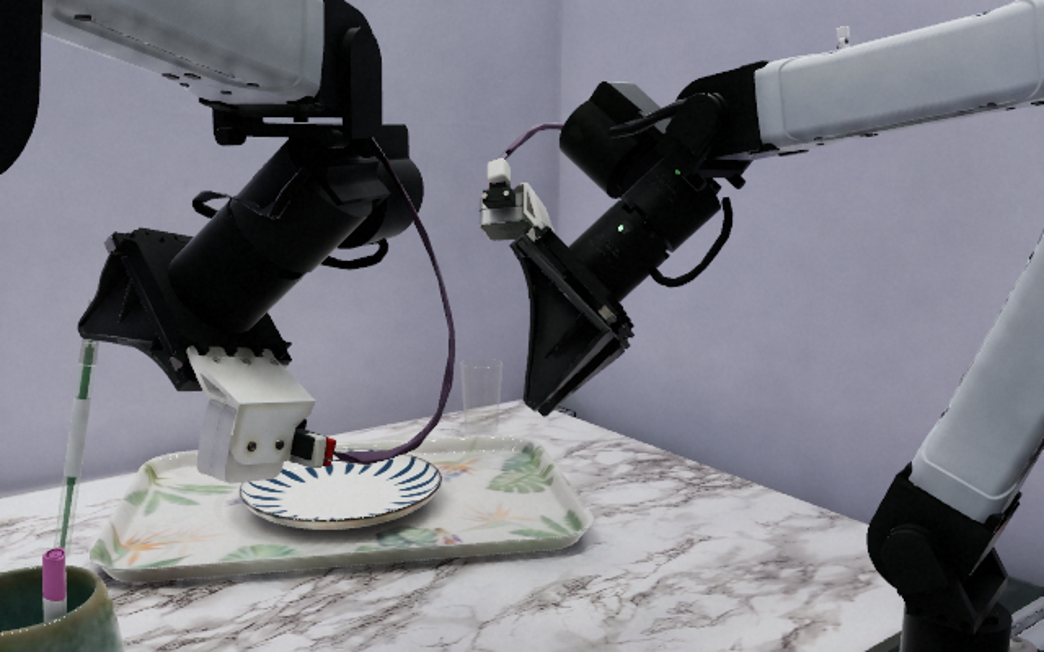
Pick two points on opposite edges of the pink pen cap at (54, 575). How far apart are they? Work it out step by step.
True size ≈ 3.3 cm
Opposite edges: (54, 547), (54, 601)
Size in the image = 601 - 547 = 54 px
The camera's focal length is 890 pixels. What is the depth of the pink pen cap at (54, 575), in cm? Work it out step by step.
Depth = focal length × true size / size in the image = 890 × 3.3 / 54 = 54.4 cm
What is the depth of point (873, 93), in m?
0.542
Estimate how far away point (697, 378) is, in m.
1.166
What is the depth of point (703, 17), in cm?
109.3
